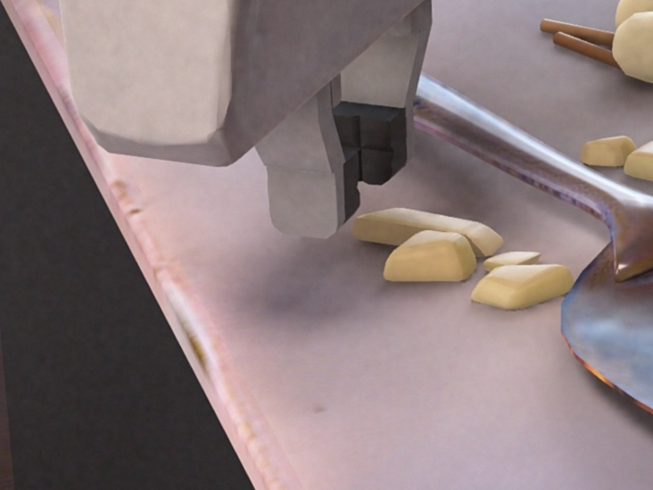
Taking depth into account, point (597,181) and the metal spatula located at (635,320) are 0.05 metres apart.
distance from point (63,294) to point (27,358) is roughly 0.04 metres
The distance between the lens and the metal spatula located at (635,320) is 0.77 metres.
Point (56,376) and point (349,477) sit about 1.02 metres from each other.
